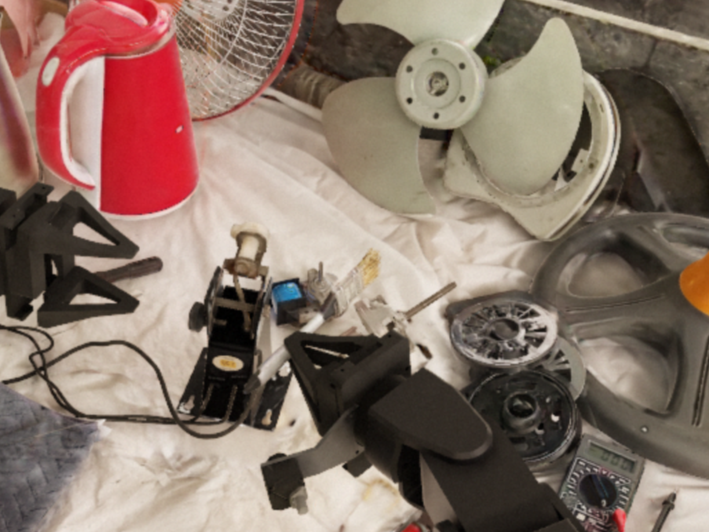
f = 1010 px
1. So how far is the silver rotor at pixel (364, 306) from the grey plastic fan housing at pixel (534, 218)?
(a) 0.31 metres
(b) 0.17 metres
(c) 0.09 metres
a
2. Distance of the grey plastic fan housing at pixel (534, 218) from the lens?
(a) 1.29 metres
(b) 2.59 metres
(c) 1.82 metres
a
3. What's the camera depth reading for the surface at (479, 314)?
(a) 1.19 metres
(b) 0.58 metres
a
4. Can you tell how far the paint brush at pixel (333, 306) is from the camera?
(a) 0.81 metres
(b) 0.52 metres
a
5. Is the silver rotor at pixel (364, 306) in front of the surface at (290, 77), as seen from the camera?
(a) Yes
(b) No
a
6. How far is the surface at (180, 146) from where the picture was taken?
(a) 2.10 metres
(b) 1.26 metres
(c) 0.76 metres
(d) 3.50 metres
b
7. Estimate how far from the lens the surface at (2, 241) is.
(a) 1.19 metres
(b) 0.80 metres
b
8. Say the depth of the surface at (389, 186).
(a) 0.86 metres
(b) 1.32 metres
b
